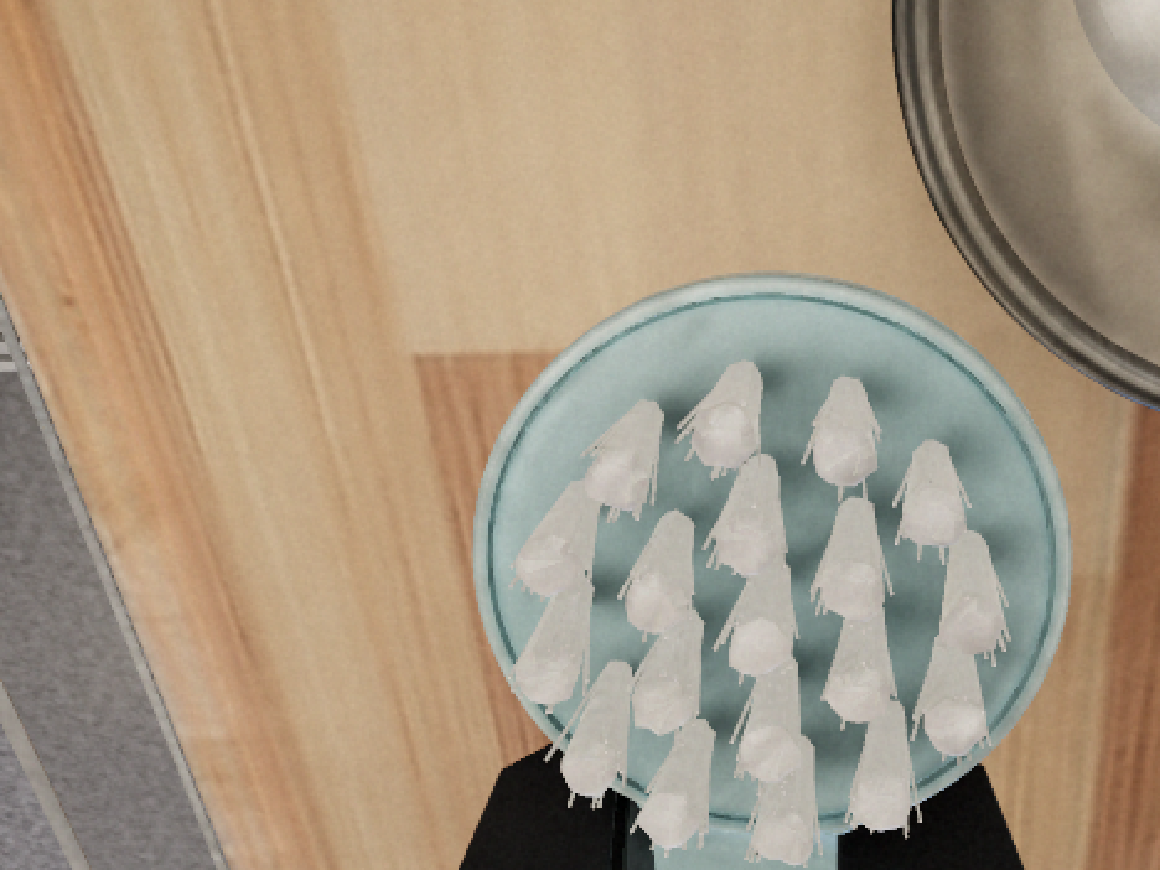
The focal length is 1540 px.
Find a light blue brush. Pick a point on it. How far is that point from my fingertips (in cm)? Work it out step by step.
Where the fingertips would meet: at (750, 815), depth ≈ 13.1 cm
Light blue brush: at (665, 536), depth ≈ 9.9 cm
Forward = object depth − fingertip depth = 9.9 − 13.1 = -3.2 cm
Right of the fingertips ≈ -0.5 cm
Down from the fingertips ≈ -2.8 cm
Distance = √(forward² + right² + down²) = √((-3.2)² + (-0.5)² + (-2.8)²) = 4.3 cm
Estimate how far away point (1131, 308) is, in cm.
15.9
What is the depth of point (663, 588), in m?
0.092
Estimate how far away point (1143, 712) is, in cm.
22.7
